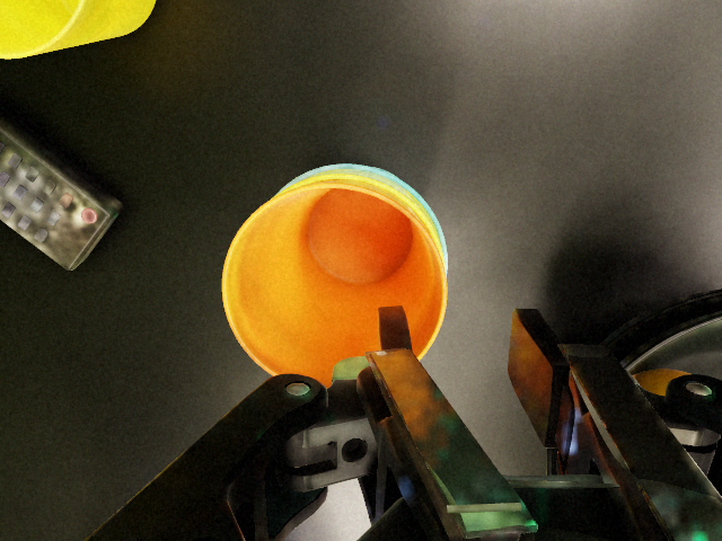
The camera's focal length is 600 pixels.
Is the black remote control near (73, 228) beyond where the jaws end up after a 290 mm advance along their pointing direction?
Nope.
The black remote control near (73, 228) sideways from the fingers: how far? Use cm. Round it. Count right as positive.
-18
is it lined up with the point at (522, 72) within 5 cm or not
Nope.
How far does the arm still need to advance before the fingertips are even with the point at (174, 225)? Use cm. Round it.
17
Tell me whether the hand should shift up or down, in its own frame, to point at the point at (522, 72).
up
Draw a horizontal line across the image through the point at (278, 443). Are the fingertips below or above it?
Above.
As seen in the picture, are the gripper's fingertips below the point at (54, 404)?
Nope.
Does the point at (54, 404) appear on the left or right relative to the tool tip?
left
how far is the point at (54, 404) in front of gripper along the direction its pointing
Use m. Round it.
0.18
